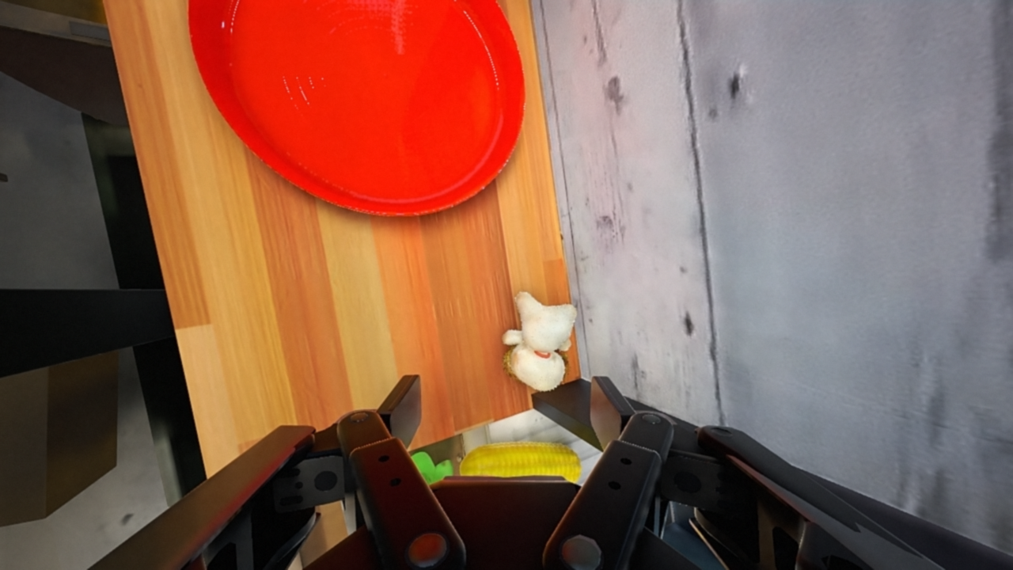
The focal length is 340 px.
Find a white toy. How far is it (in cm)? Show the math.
Position in the image: (536, 341)
Edges: (527, 384), (548, 306)
Apparent span = √((548 - 527)² + (384 - 306)²) = 81 px
Actual span ≈ 5.6 cm
Depth = focal length × actual span / apparent span = 340 × 5.6 / 81 = 23.5 cm
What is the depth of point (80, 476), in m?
0.50
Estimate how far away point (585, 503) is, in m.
0.06
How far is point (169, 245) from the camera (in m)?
0.18
